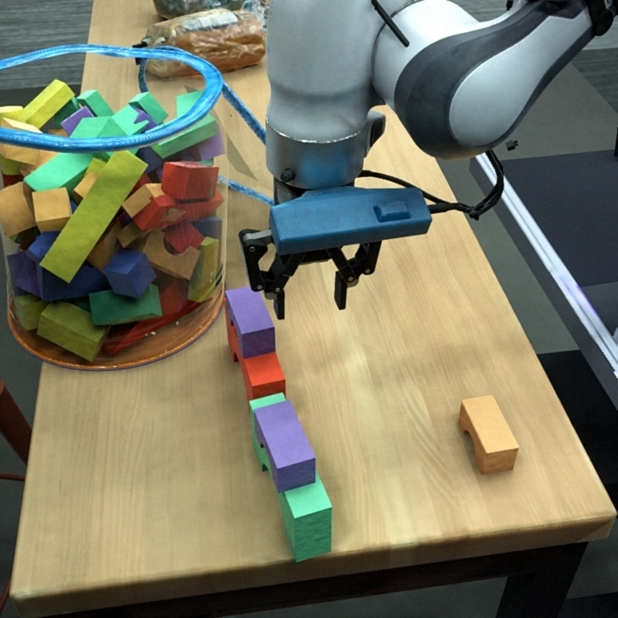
Guess how far the purple small arch block @ (251, 338) is from the lens. (Unit: m) Just the number.
Answer: 0.852
camera to the small wooden arch block @ (496, 455) distance pls
(Unit: m) Just the number.
Answer: 0.823
How far away from the viewer does point (34, 466) sit (m)? Just the number.
Answer: 0.853
Point (537, 23): less than 0.34 meters from camera? True or false?
Answer: False.
Please tell me whether point (123, 380) or point (275, 508) is farther from the camera.
Answer: point (123, 380)
Point (212, 592): less than 1 meter from camera? True or false?
Answer: True.
What depth does the camera see point (269, 454) at (m)? Just the number.
Answer: 0.731
